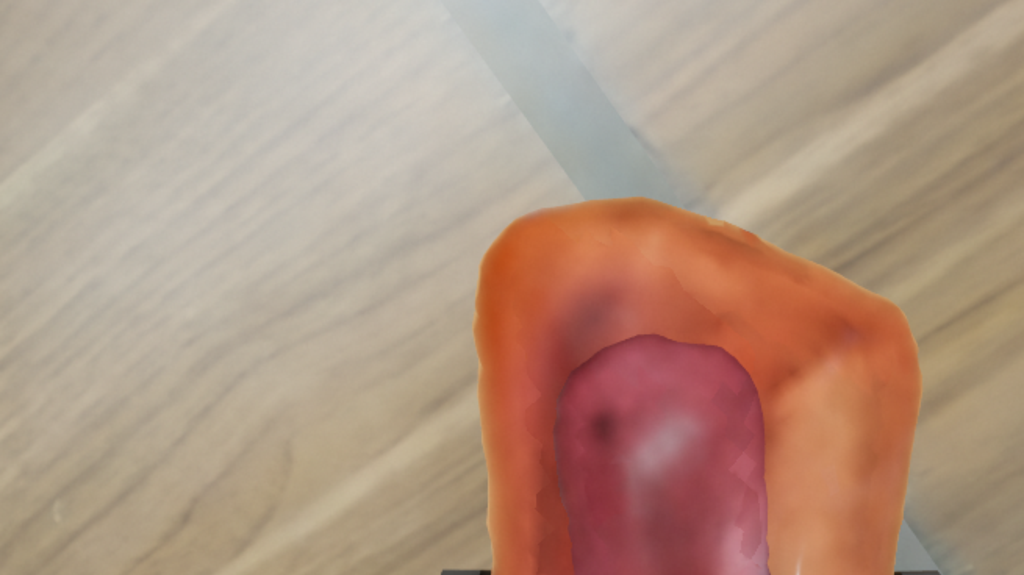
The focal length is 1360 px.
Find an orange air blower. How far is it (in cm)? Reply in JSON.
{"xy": [696, 385], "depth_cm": 13.5}
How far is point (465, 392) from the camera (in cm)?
34.1
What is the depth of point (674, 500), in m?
0.135
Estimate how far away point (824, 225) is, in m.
0.325
